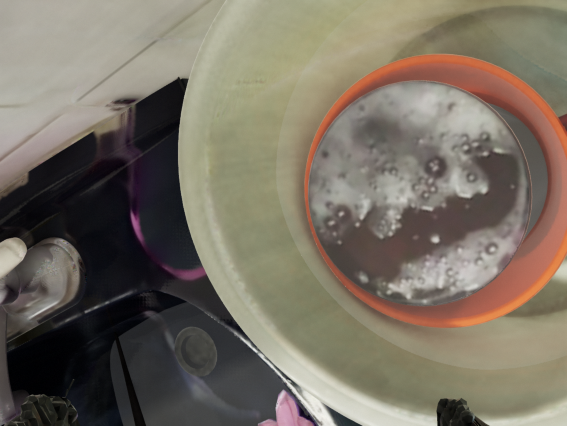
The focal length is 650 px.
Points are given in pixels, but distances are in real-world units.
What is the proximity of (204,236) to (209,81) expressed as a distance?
75 mm

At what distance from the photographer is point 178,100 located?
39.8 cm

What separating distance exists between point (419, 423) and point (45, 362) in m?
0.448

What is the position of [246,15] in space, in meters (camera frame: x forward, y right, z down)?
(0.291, -0.017, -0.089)

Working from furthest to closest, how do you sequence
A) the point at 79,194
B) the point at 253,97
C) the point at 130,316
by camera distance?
the point at 130,316
the point at 79,194
the point at 253,97

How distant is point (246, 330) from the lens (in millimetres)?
320

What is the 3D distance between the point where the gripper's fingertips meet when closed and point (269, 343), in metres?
0.219

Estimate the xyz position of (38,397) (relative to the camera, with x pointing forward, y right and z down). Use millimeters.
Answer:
(83, -32, 24)

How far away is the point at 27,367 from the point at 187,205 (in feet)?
1.237

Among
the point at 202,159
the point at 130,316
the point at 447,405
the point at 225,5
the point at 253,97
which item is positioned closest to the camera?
the point at 447,405

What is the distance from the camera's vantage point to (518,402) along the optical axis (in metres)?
0.282

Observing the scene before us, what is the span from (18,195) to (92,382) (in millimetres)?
287

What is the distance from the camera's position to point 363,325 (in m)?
0.361

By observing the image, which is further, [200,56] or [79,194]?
[79,194]

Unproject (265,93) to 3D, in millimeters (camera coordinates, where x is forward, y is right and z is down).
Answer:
(344, -10, -64)

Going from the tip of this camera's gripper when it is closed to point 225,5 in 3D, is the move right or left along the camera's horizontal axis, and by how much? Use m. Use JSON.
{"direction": "left", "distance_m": 0.022}

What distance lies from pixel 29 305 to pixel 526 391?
33.6 centimetres

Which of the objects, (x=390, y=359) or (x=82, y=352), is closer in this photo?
(x=390, y=359)

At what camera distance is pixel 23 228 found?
47.4cm

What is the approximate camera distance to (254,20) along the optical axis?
29.5 cm

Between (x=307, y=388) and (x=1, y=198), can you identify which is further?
(x=1, y=198)

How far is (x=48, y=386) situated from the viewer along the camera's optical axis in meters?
0.635

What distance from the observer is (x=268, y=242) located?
35.2 cm

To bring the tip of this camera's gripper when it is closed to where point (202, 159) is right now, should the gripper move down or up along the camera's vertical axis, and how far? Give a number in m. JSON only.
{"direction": "up", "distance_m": 0.059}

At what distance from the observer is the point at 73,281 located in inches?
17.87

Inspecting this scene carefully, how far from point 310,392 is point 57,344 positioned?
362 millimetres

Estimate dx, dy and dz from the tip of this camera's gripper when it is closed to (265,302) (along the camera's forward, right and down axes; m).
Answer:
(0.227, -0.005, 0.012)
